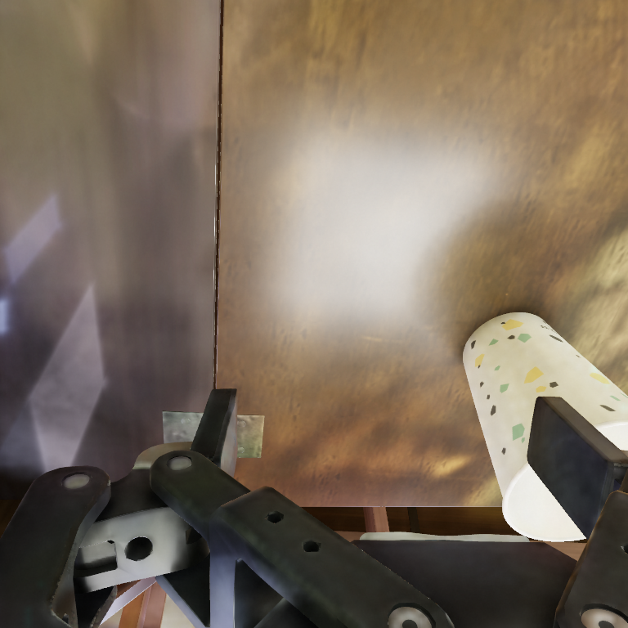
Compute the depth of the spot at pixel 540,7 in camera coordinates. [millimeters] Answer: 252 millimeters.
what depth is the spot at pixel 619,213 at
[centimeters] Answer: 31.5 centimeters.
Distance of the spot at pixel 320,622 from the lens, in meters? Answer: 0.074 meters.
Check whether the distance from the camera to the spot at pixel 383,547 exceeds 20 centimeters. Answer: No.
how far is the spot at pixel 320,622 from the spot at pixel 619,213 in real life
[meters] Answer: 0.312 meters.
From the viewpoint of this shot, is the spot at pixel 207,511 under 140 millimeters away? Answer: Yes.
